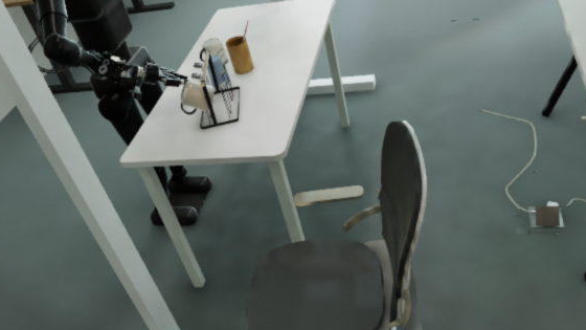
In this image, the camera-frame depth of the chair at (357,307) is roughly 1.69 m.
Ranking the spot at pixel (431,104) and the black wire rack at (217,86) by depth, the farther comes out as the spot at pixel (431,104).
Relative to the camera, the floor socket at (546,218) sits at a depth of 2.34 m.
